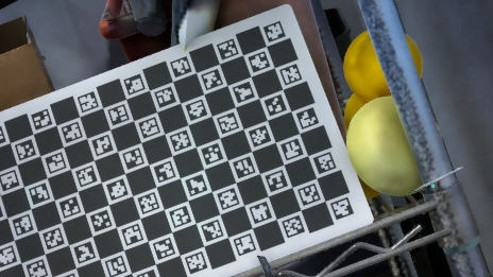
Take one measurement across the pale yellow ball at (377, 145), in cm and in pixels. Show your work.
Real size ≈ 7.4 cm
Opposite edges: (363, 106), (395, 196)
Size in the image = √((395 − 363)² + (196 − 106)²) = 96 px
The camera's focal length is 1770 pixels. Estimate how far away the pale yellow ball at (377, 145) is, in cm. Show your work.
Distance = focal length × real size ÷ size in the image = 1770 × 7.4 ÷ 96 = 136.4 cm
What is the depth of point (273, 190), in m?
1.38
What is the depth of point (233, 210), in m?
1.38
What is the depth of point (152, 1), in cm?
141.3
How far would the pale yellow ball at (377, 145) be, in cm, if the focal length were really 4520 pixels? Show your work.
Distance = focal length × real size ÷ size in the image = 4520 × 7.4 ÷ 96 = 348.4 cm
